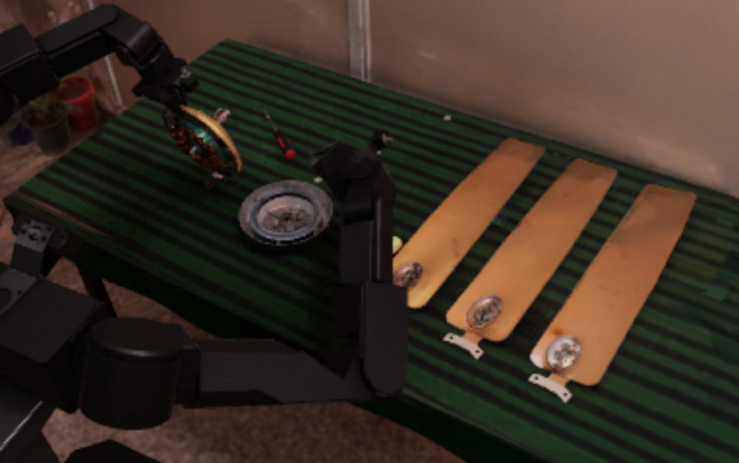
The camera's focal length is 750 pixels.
[request] Depth estimate for the tan fan blade at <610, 295>, please.
(A) 0.6 m
(B) 2.3 m
(C) 0.9 m
(D) 1.4 m
[reply] (D) 1.4 m
[request] What's the distance to the point at <732, 128> from the camera position?
(A) 3.0 m
(B) 1.6 m
[reply] (B) 1.6 m
[request] Tell me if the round motor component at <223, 159> is beyond 2 m from the camera.
(A) No
(B) Yes
[reply] (A) No
